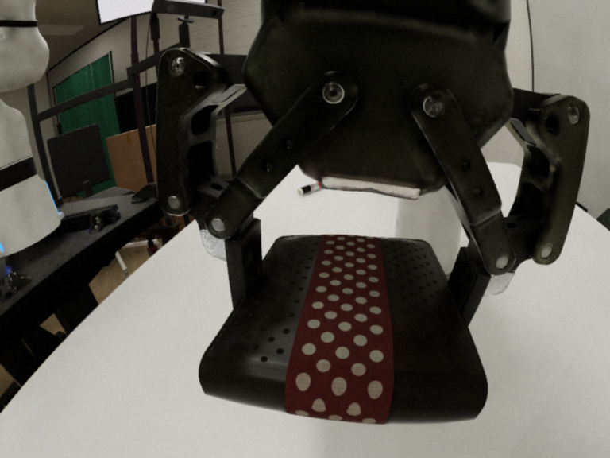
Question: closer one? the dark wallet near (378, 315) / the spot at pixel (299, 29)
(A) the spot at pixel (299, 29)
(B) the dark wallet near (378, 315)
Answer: A

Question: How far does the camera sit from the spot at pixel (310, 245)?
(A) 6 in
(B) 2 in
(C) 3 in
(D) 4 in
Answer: A

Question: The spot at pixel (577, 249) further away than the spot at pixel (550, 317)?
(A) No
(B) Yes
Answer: B

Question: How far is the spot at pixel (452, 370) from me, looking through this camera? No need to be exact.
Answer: 3 in

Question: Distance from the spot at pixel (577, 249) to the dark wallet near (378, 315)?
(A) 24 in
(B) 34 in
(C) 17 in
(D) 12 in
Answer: C

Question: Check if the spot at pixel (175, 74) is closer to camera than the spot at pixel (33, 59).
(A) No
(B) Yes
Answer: B

